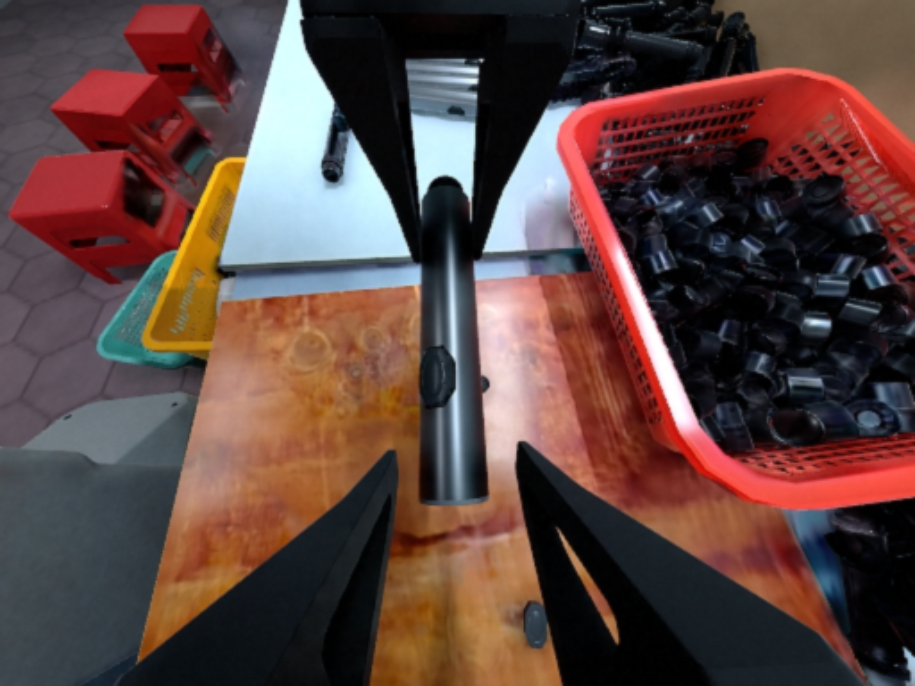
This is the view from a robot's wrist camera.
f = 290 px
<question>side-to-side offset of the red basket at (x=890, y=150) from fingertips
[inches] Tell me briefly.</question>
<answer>My estimate is 13.7 in right.</answer>
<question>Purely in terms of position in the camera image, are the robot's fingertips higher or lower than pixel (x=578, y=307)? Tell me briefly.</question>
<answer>In the camera image, the robot's fingertips appear lower than pixel (x=578, y=307).</answer>
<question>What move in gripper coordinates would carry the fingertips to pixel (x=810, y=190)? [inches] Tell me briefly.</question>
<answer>You'd move 12.7 in right, 4.3 in up and 7.6 in forward.</answer>
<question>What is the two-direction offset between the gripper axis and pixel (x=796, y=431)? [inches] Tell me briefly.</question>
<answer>It's 9.3 in right and 2.0 in down.</answer>
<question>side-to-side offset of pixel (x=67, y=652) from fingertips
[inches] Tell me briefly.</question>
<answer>My estimate is 11.6 in left.</answer>
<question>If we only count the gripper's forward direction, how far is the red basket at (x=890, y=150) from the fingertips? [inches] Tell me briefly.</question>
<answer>The red basket at (x=890, y=150): 6.7 in.</answer>
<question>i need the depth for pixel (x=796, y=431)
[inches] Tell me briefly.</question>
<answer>It's 7.9 in away.</answer>
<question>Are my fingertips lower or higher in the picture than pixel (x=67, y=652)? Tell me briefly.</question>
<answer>The fingertips are higher in the picture.</answer>
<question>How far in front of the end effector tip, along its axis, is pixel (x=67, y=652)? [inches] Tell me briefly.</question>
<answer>Estimated 1.6 in.</answer>
